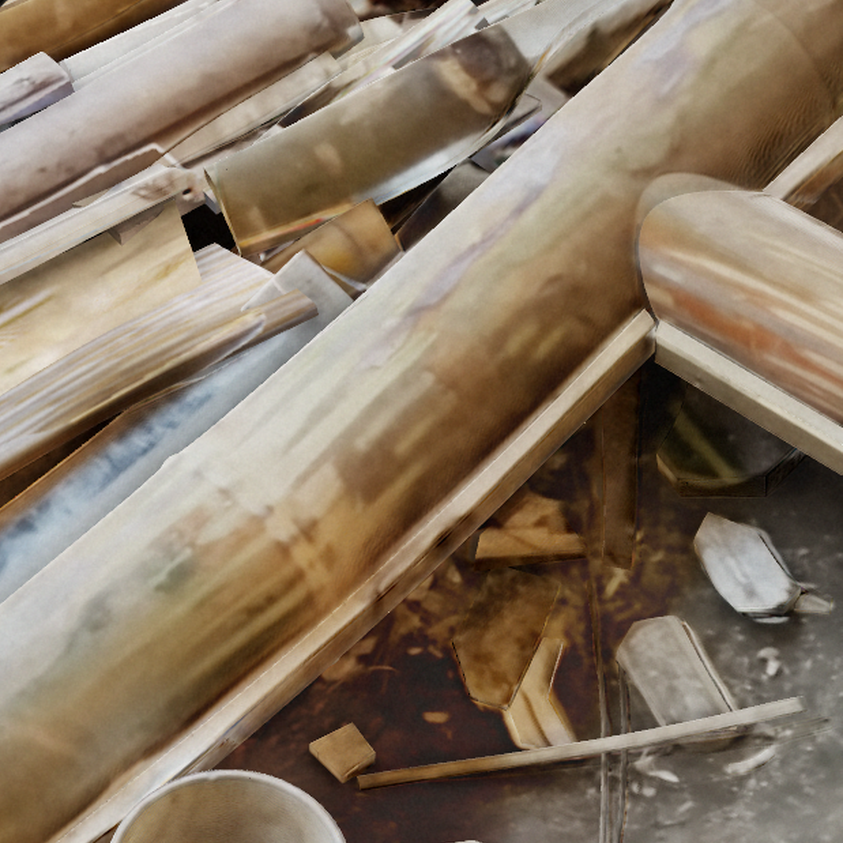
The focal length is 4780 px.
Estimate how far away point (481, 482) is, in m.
2.068
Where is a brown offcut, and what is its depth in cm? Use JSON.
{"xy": [531, 544], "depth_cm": 214.1}
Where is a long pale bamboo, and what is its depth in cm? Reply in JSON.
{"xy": [200, 63], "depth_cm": 217.4}
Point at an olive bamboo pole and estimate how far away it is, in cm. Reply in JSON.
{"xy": [439, 87], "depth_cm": 215.6}
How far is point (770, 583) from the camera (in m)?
2.118
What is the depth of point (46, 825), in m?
1.956
